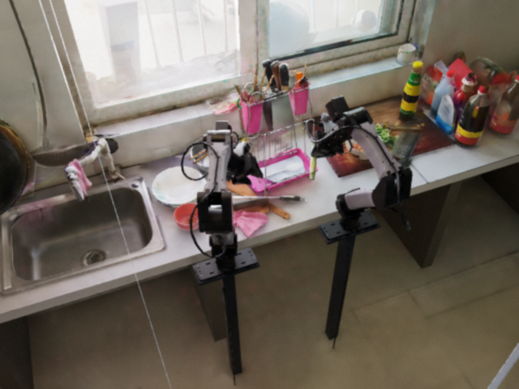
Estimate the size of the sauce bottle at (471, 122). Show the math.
Real span ≈ 27.0 cm
Edges: (462, 145), (488, 85)
Span in the image = √((488 − 462)² + (145 − 85)²) = 65 px
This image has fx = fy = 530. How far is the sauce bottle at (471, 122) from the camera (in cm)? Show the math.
Depth = focal length × real span ÷ span in the image = 530 × 27.0 ÷ 65 = 220.2 cm
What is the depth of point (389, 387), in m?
2.245
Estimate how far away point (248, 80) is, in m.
2.150
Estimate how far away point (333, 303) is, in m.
2.200
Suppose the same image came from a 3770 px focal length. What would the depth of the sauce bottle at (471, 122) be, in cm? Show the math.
Depth = focal length × real span ÷ span in the image = 3770 × 27.0 ÷ 65 = 1566.0 cm
